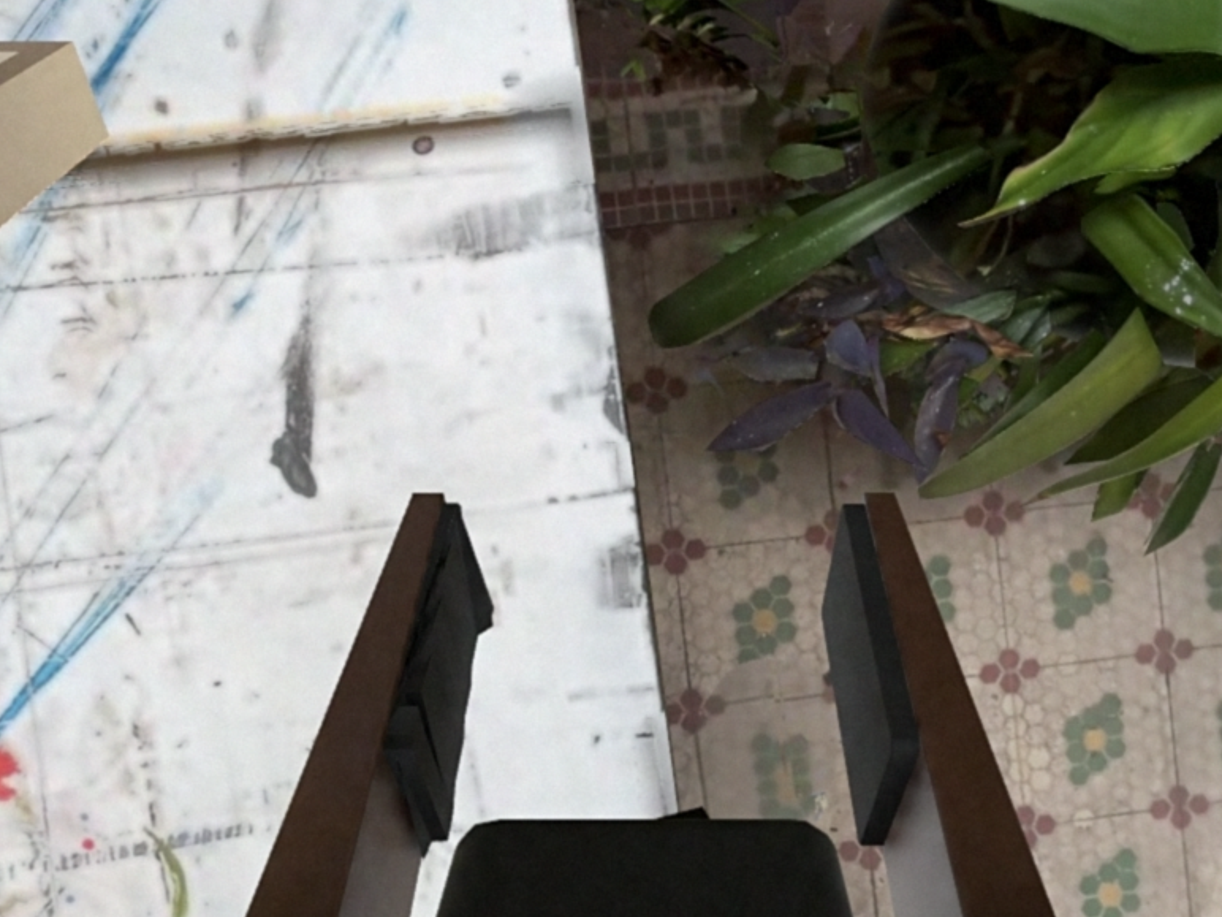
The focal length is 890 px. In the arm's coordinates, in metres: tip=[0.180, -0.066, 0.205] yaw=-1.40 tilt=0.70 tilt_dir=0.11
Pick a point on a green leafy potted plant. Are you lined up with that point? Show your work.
Green leafy potted plant: at (1210, 86)
Going straight down, the gripper lands at: (630, 470)
Error right in the image ≈ 0.258 m
Error up in the image ≈ 0.159 m
Image right, in the arm's axes = (cos(yaw), sin(yaw)) = (cos(-1.40), sin(-1.40)) = (0.170, -0.985)
Image up, in the arm's axes = (-sin(yaw), cos(yaw)) = (0.985, 0.170)
Move = error right × image right + error up × image up = 0.258 × (0.170, -0.985) + 0.159 × (0.985, 0.170) = (0.200, -0.227) m
Goal = tip + move = (0.180, -0.066) + (0.200, -0.227) = (0.380, -0.293) m
Distance to move = √(0.200² + (-0.227)²) = 0.303 m
Lined up (within 0.02 m)? 0.303 ≥ 0.02, so no
